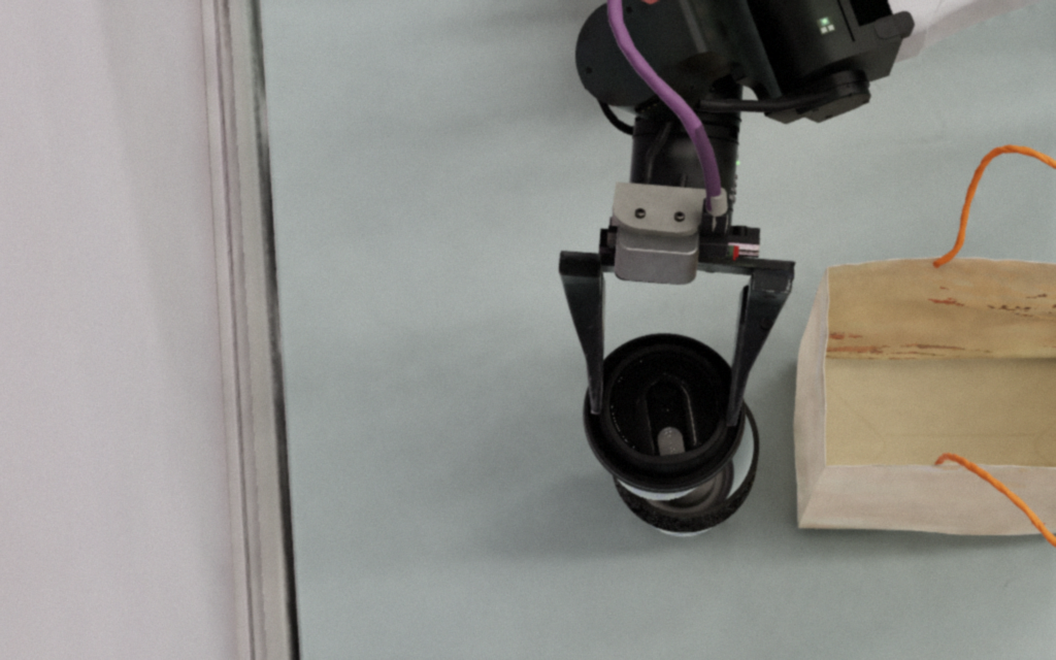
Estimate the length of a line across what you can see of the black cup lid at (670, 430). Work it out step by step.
Real size: about 9.1 cm
Opposite edges: (632, 340), (694, 487)
Size in the image = sqrt((694 - 632)^2 + (487 - 340)^2) = 160 px
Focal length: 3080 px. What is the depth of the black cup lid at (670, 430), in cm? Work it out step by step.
Depth = focal length * real size / size in the image = 3080 * 9.1 / 160 = 175.2 cm
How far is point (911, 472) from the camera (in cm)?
172.4
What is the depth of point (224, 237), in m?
2.045
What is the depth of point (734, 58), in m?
1.602
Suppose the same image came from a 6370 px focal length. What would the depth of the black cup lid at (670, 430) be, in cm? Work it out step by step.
Depth = focal length * real size / size in the image = 6370 * 9.1 / 160 = 362.3 cm
